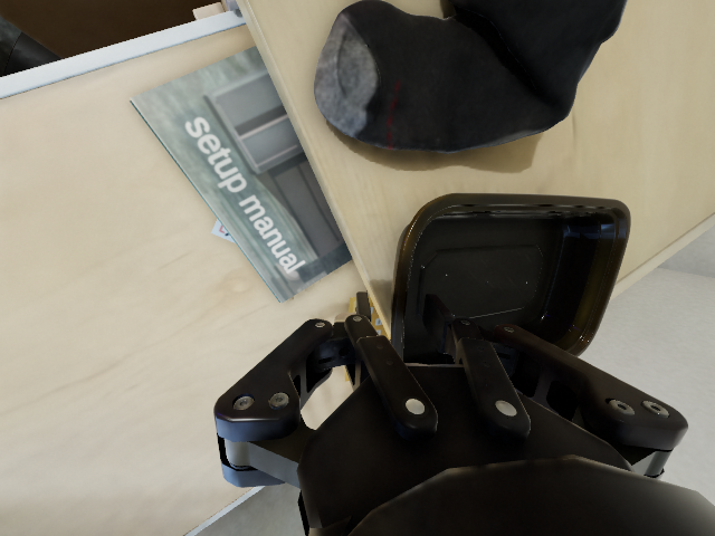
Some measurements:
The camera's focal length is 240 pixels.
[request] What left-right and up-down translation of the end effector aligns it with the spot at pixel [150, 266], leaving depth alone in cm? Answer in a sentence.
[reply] In the plane at right angles to the fingers, the tool must move to align with the spot at pixel [150, 266] by 16.5 centimeters left and 2.6 centimeters up.
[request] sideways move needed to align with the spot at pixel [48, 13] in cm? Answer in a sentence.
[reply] Taken left-right from the claw, the spot at pixel [48, 13] is located 32.1 centimeters left.
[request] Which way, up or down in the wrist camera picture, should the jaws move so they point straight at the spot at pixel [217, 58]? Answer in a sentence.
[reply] Per the wrist feed, pointing the jaws at the spot at pixel [217, 58] needs a move up.
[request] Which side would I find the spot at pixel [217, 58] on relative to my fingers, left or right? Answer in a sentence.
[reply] In the photo, the spot at pixel [217, 58] is found to the left of the gripper.
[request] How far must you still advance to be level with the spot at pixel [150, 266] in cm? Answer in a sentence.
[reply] The forward distance from the fingertips along the gripper's pointing direction to the spot at pixel [150, 266] is 0.7 centimeters.
